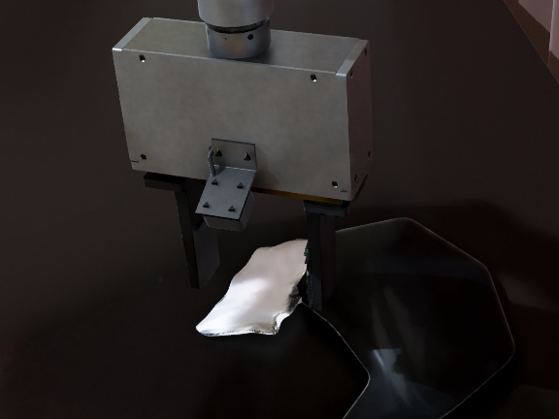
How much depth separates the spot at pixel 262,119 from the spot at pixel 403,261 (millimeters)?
150
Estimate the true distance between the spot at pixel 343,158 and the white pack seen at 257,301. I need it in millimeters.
182
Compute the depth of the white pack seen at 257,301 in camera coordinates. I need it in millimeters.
850
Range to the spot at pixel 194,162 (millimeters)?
741
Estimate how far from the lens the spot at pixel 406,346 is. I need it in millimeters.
793
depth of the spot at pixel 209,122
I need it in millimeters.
721
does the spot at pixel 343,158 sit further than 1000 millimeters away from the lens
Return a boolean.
False
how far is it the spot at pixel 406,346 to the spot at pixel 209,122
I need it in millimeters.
198
